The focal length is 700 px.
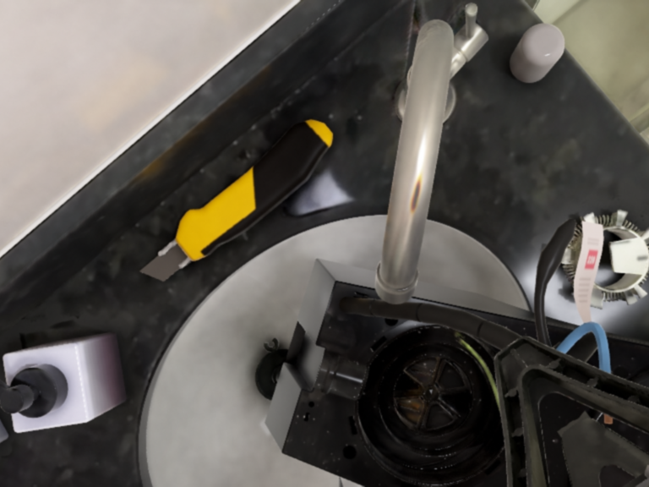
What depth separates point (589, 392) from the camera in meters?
0.199

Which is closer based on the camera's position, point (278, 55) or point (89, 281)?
point (278, 55)

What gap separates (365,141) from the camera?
1.739ft

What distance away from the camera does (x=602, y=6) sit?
1441mm

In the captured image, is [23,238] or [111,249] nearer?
[23,238]

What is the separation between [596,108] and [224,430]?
418mm

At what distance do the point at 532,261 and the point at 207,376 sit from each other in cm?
30.4

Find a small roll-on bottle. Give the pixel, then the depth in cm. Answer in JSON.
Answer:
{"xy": [537, 40], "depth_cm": 46.4}

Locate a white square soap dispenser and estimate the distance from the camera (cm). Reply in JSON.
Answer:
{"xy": [67, 396], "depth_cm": 47.9}

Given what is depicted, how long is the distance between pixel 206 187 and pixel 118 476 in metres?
0.234

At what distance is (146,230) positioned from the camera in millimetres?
546

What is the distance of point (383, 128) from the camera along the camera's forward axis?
0.529 metres

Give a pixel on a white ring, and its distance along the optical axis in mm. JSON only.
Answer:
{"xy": [632, 254], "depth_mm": 475}

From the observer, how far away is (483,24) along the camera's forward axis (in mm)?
522

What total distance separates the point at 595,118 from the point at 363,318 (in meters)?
0.226

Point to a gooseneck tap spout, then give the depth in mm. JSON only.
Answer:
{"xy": [417, 161], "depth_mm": 296}

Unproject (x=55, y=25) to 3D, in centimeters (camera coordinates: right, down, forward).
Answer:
(-11.3, -9.1, 29.5)

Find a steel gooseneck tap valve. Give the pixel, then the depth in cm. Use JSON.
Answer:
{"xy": [464, 45], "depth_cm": 47.2}

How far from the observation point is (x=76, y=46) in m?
0.320

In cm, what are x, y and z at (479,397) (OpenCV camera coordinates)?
(11.1, 11.0, 50.3)

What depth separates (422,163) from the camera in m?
0.297

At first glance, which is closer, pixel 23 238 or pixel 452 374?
pixel 23 238
